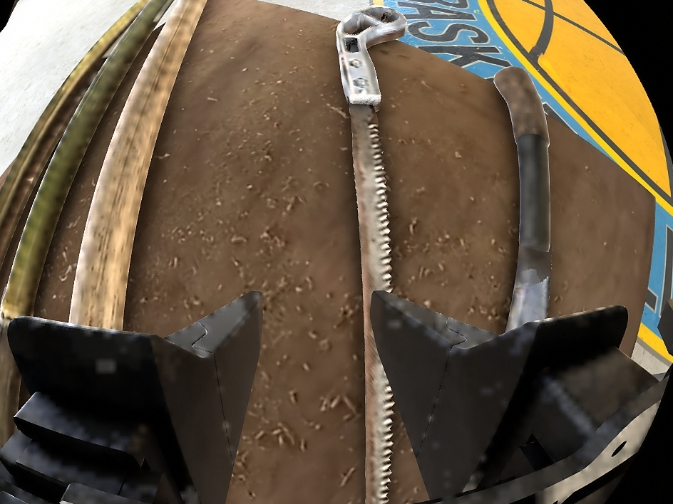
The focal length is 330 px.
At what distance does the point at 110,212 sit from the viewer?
161 mm

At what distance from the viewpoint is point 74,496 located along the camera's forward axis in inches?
0.82

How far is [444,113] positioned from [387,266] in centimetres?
13.2

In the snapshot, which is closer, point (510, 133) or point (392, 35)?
point (510, 133)

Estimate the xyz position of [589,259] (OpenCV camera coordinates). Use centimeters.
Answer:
(17.5, 0.9, 18.4)

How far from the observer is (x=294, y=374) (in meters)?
0.165

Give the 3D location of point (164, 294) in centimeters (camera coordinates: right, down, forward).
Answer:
(-10.2, 2.7, 17.9)

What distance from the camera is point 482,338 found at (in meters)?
0.067

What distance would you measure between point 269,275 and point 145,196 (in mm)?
112

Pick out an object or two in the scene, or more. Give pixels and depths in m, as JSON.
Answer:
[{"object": "machete", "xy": [535, 207], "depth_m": 0.179}, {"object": "light tan bamboo stick", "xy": [90, 305], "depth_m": 0.141}, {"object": "pruning saw", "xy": [376, 451], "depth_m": 0.146}, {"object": "green bamboo pole", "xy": [24, 256], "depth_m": 0.160}]

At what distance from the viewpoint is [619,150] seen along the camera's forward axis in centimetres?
117.6

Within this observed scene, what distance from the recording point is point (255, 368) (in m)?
0.093

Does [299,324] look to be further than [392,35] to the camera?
No

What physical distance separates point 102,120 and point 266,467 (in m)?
0.309

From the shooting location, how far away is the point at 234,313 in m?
0.082

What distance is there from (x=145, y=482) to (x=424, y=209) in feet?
0.629

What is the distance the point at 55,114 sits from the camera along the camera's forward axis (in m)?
0.208
